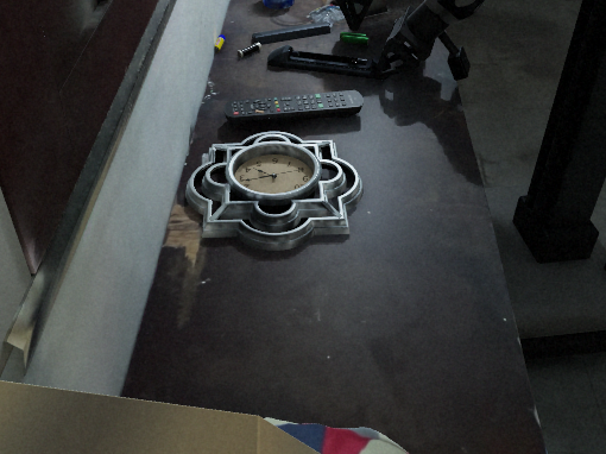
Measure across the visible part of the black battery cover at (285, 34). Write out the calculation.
Real size: about 15.0 cm
Endpoints: (255, 39), (330, 27)
Apparent size = sqrt((330 - 255)^2 + (39 - 27)^2) = 76 px
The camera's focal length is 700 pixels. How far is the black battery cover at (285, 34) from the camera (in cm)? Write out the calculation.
Depth = focal length * real size / apparent size = 700 * 15.0 / 76 = 138.2 cm
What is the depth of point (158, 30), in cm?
84.1
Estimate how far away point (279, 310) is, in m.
0.833
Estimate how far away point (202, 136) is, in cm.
112.2
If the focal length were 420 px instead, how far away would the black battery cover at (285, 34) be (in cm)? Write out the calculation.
Depth = focal length * real size / apparent size = 420 * 15.0 / 76 = 82.9 cm
